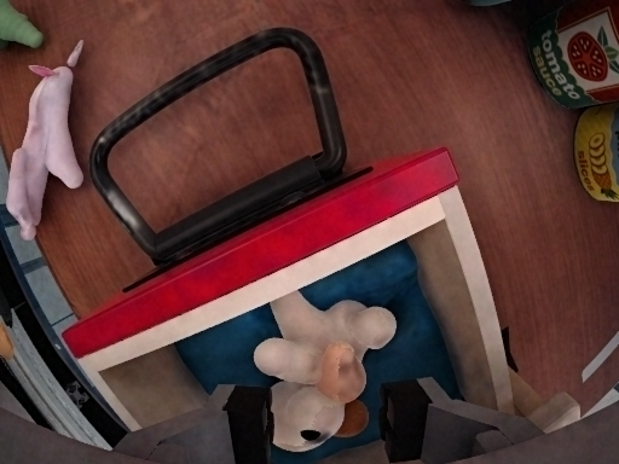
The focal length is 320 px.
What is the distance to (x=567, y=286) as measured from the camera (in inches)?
6.42

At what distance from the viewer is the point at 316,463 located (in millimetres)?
126

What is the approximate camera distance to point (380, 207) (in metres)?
0.065

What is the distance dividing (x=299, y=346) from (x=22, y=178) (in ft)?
0.527

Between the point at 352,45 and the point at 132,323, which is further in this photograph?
the point at 352,45

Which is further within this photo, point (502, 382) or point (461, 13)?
point (461, 13)

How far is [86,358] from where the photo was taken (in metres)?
0.070

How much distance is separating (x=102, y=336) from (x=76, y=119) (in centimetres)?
13.5

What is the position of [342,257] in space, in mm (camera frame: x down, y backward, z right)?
(5, -67, 7)

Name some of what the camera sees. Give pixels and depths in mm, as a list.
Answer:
- open drawer (139, 377): 87 mm
- pink plush toy (28, 181): 121 mm

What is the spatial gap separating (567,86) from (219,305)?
0.198 m

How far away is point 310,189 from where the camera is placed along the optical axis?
3.82 inches

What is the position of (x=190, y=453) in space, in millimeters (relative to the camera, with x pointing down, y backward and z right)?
(47, -53, -25)

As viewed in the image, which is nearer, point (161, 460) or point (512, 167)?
point (161, 460)

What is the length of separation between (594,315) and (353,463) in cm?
20.9

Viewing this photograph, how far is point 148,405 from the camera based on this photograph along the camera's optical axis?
0.272 ft

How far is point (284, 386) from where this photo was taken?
0.363 ft

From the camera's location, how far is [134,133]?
0.458ft
